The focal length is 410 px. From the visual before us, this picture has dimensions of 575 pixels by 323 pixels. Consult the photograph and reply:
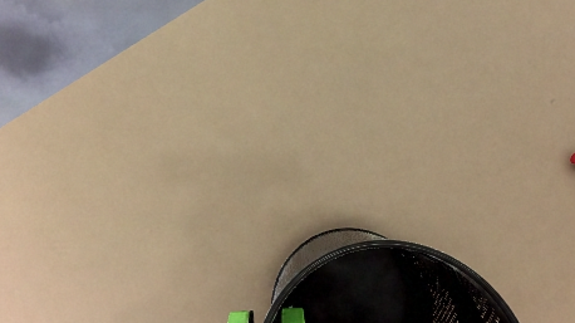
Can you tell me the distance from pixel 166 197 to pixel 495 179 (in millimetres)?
188

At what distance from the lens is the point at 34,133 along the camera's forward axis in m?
0.244

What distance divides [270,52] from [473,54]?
0.121m

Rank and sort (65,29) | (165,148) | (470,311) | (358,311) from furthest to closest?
(65,29) → (165,148) → (358,311) → (470,311)

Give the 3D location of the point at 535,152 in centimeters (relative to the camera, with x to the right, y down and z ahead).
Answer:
(14.0, -0.5, 23.8)

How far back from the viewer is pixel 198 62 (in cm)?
24.8

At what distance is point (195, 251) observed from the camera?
234 millimetres

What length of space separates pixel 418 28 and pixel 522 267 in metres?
0.147

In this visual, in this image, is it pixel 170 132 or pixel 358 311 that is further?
pixel 170 132

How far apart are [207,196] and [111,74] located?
0.323 ft

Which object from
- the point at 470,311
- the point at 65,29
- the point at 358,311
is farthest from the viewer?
the point at 65,29

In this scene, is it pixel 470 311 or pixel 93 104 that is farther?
pixel 93 104

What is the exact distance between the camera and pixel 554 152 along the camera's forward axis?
0.779 ft

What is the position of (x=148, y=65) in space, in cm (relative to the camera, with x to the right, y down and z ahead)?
(-8.7, -6.0, 24.8)

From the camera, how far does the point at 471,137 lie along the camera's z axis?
23.9cm

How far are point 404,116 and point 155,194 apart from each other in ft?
0.504

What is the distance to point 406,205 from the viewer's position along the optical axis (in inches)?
9.27

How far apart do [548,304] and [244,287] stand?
0.533ft

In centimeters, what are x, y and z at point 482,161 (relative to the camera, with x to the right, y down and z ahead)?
(11.1, 0.0, 23.8)

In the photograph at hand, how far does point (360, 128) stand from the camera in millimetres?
241

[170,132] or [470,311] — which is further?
[170,132]

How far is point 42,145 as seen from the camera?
0.243 m

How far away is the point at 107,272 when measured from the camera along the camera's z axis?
234mm
